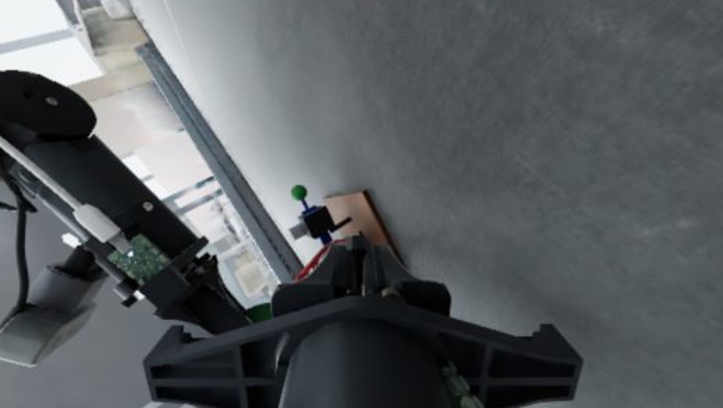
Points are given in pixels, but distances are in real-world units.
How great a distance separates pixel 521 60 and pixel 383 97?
100 mm

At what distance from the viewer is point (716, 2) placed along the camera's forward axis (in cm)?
7.8

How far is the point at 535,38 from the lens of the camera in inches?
4.50

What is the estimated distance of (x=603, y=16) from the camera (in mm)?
96

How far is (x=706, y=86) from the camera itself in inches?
3.42

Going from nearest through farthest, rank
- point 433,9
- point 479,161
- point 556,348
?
1. point 556,348
2. point 433,9
3. point 479,161

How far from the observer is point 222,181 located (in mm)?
1039

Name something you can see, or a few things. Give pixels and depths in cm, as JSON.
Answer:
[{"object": "long grey rail", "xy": [245, 187], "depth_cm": 104.6}]

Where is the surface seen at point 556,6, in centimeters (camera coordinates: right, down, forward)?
(6.9, -7.0, 10.4)

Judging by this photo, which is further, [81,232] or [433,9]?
[81,232]

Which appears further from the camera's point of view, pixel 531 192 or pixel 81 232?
pixel 81 232

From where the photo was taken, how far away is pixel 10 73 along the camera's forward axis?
0.640ft

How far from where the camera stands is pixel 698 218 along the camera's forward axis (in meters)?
0.105

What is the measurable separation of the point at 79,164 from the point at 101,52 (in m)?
1.601

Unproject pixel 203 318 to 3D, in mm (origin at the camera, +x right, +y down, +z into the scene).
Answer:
(-128, 92, 242)

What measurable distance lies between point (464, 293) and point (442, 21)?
203 mm

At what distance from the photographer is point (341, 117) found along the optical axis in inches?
10.63

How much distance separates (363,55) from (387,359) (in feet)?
0.605
